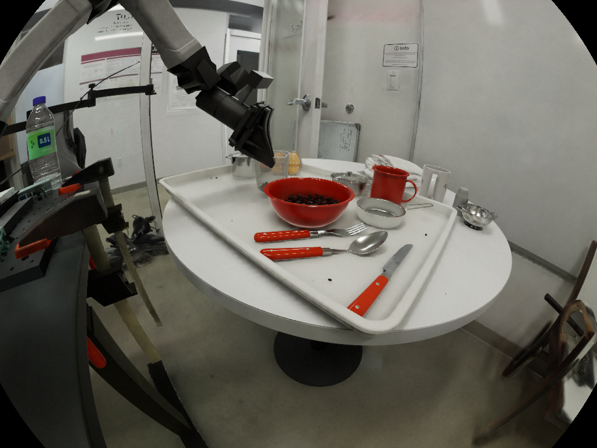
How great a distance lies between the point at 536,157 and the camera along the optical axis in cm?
55.5

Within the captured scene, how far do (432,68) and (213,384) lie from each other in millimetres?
1676

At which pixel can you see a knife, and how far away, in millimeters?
(372, 289), 249 millimeters

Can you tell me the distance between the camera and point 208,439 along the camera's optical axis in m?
0.514

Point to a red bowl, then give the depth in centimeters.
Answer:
[299,184], 48.0 centimeters

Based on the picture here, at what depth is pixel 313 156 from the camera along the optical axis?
46.47 inches

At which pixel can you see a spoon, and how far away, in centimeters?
[370,239], 35.1 centimeters

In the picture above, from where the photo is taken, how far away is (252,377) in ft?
2.576

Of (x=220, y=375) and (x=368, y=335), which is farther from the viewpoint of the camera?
(x=220, y=375)

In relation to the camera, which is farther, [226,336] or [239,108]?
[226,336]

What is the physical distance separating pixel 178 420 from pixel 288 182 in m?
0.711

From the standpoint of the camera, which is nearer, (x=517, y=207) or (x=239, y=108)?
(x=239, y=108)

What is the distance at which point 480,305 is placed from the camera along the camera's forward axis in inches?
9.12

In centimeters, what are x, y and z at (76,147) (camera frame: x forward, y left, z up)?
(81.1, 122.0, 41.7)

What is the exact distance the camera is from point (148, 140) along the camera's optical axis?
52.70 inches

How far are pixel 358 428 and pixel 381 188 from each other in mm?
821

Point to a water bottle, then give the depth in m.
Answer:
[46, 169], 0.238 m

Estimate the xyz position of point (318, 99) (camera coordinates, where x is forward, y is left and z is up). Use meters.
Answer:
(1.047, -0.097, 0.621)

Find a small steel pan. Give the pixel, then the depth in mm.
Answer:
(382, 217), 399 mm

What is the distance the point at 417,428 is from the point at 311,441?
40.6 cm

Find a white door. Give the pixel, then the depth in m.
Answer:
(315, 86), 1.008 m

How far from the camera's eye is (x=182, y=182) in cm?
60.4

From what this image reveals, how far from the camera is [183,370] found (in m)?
0.758
